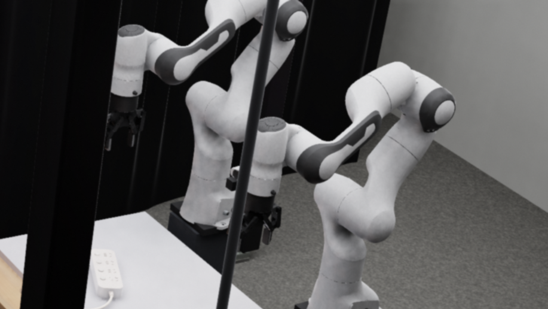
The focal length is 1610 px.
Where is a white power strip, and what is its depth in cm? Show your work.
Pixel: (104, 285)
Opposite edges: (92, 276), (119, 270)
Size in pixels = √((119 − 92)² + (276 − 270)²) = 28 px
Real size ≈ 7.3 cm
Distance from the camera = focal length × real size / size in pixels = 1610 × 7.3 / 28 = 419.8 cm
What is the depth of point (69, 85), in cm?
244.8
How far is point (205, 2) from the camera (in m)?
5.95
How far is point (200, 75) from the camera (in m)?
6.09
